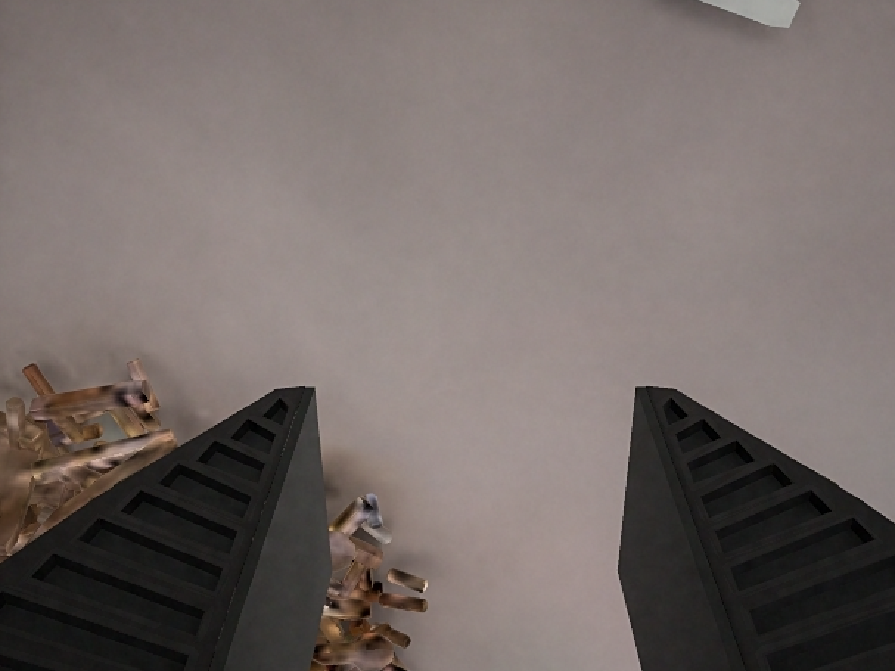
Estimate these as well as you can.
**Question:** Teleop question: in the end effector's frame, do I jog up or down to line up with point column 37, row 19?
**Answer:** Go up.

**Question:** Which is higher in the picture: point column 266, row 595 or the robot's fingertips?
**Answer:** In the picture, the robot's fingertips appear higher than point column 266, row 595.

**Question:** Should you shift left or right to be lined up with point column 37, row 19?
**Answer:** It's left for point column 37, row 19.

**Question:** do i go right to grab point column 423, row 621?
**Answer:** No

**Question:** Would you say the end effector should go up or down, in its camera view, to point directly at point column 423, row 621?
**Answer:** Down, in its own frame.

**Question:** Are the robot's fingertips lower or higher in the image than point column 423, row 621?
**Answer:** In the image, the robot's fingertips appear higher than point column 423, row 621.

